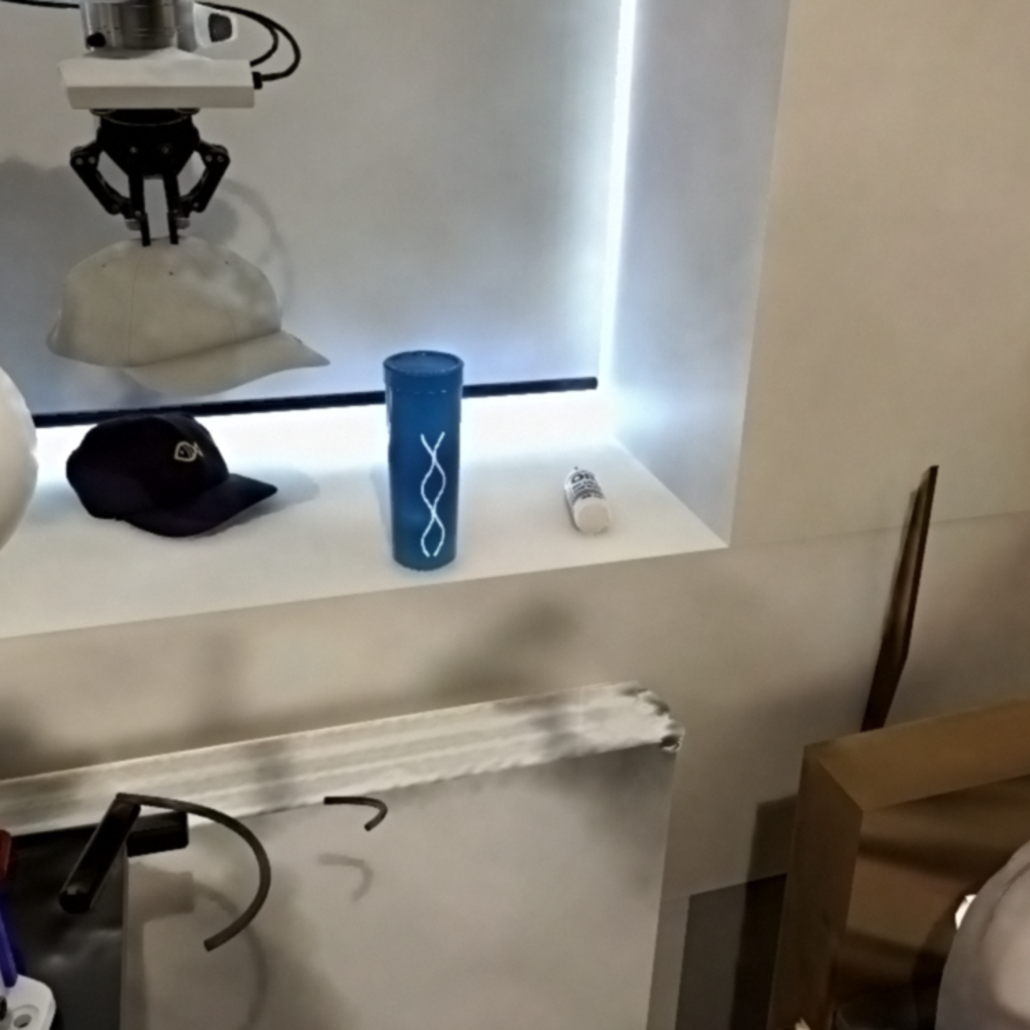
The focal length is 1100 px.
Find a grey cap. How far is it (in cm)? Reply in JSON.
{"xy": [160, 292], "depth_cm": 95.1}
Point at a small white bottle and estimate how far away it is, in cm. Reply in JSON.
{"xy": [586, 507], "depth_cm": 122.7}
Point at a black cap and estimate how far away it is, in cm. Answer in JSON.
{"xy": [105, 472], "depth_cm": 121.7}
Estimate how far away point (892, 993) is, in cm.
110.8
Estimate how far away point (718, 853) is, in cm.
139.9
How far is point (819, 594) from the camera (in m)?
1.29
